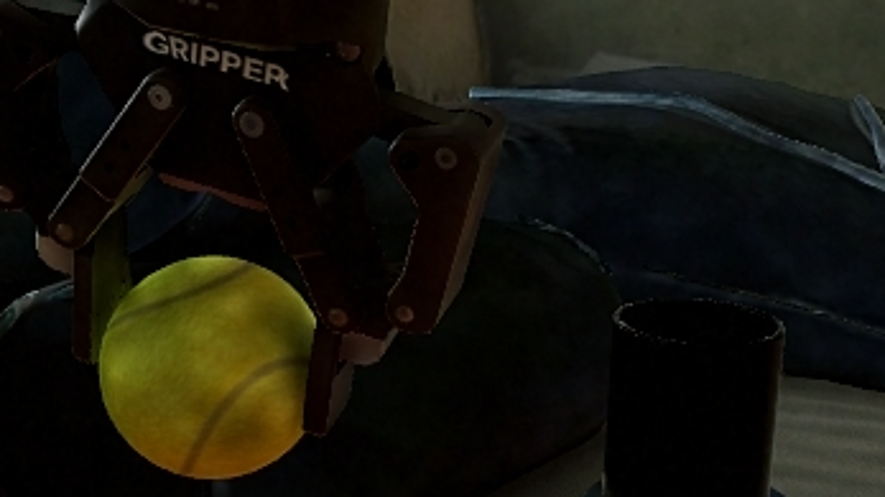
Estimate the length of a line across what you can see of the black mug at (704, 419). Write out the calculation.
Real size: about 8.0 cm
Endpoints: (607, 410), (775, 426)
Size in the image = sqrt((775 - 607)^2 + (426 - 410)^2) = 169 px
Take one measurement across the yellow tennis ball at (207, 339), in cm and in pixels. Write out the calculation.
Real size: about 6.3 cm
Endpoints: (194, 479), (215, 257)
Size in the image = sqrt((215 - 194)^2 + (479 - 257)^2) = 223 px
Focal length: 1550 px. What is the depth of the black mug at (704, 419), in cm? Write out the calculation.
Depth = focal length * real size / size in the image = 1550 * 8.0 / 169 = 73.4 cm
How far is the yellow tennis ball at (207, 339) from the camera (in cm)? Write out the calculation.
Depth = focal length * real size / size in the image = 1550 * 6.3 / 223 = 43.8 cm
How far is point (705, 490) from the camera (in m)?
0.727
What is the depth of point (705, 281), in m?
1.049
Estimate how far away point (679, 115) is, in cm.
114.4
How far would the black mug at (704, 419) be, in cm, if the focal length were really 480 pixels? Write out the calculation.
Depth = focal length * real size / size in the image = 480 * 8.0 / 169 = 22.7 cm
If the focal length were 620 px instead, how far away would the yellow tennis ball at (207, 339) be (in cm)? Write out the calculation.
Depth = focal length * real size / size in the image = 620 * 6.3 / 223 = 17.5 cm
